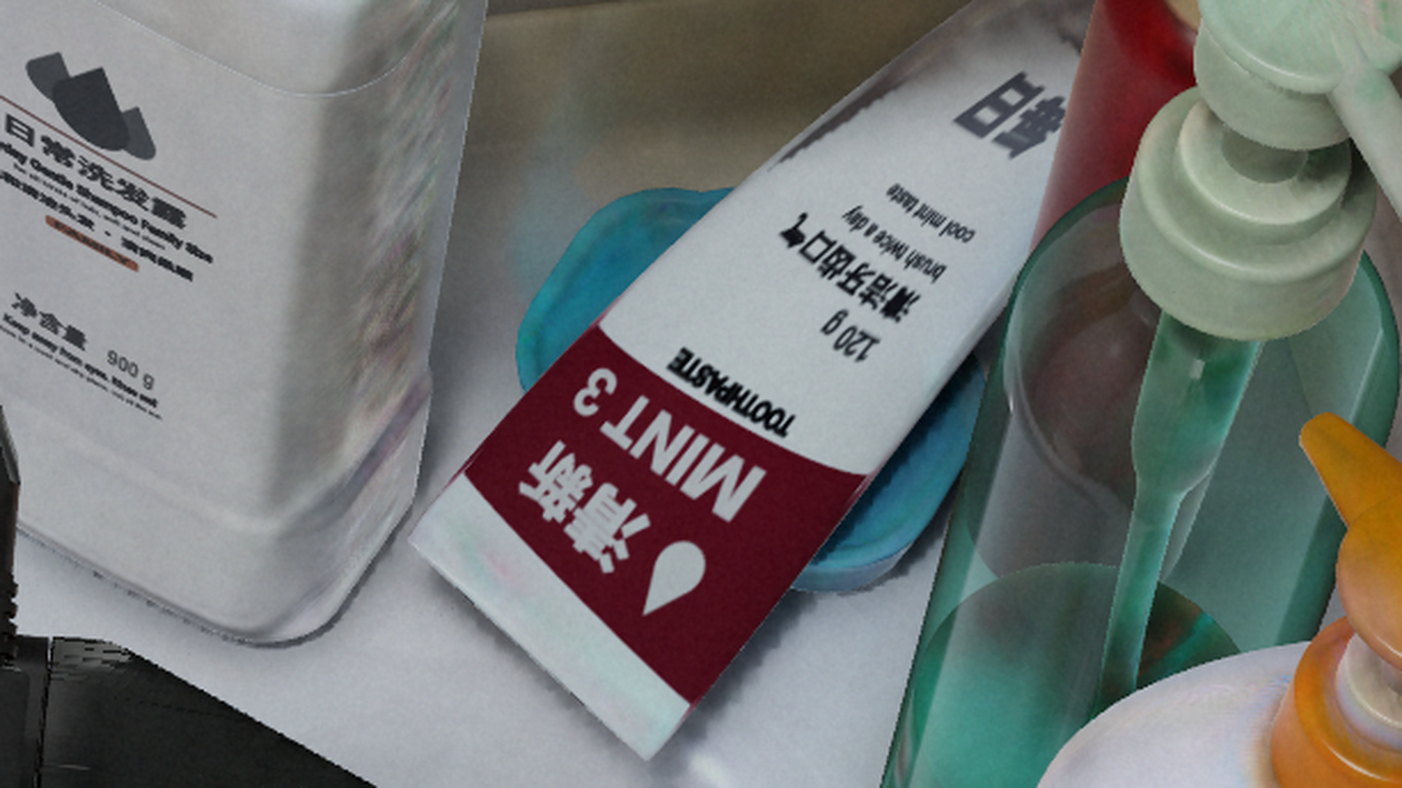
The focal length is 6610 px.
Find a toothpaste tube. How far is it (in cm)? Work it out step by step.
Pixel: (759, 434)
Opposite edges: (685, 231), (918, 418)
Size in pixels = sqrt((918 - 685)**2 + (418 - 231)**2) = 299 px
Real size ~ 5.1 cm
Depth = focal length * real size / size in pixels = 6610 * 5.1 / 299 = 112.7 cm
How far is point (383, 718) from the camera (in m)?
1.124
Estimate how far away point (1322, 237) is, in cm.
94.9
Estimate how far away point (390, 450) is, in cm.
109.5
